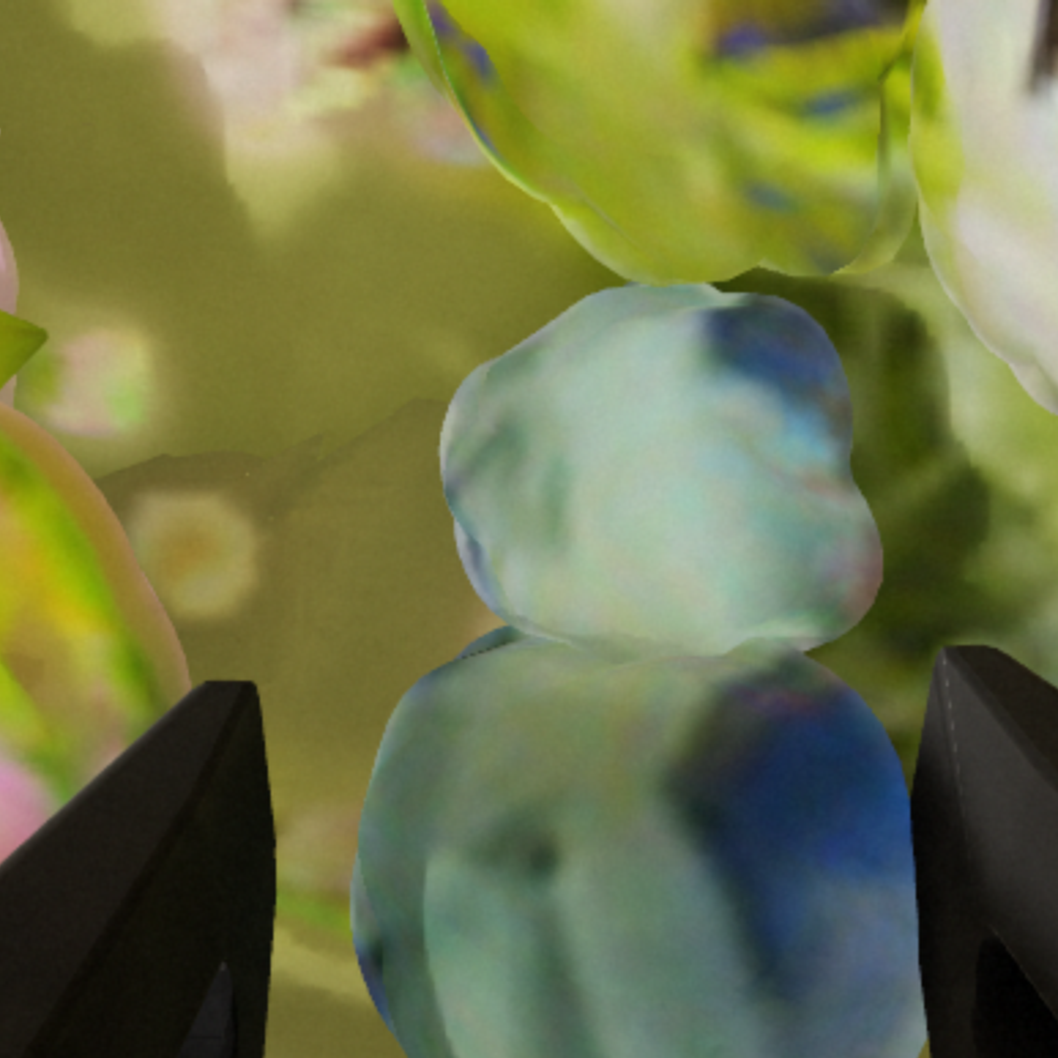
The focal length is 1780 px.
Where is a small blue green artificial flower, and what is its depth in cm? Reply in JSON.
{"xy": [690, 911], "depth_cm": 9.0}
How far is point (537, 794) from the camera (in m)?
0.095
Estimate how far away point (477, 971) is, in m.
0.097
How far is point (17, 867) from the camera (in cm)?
6.8
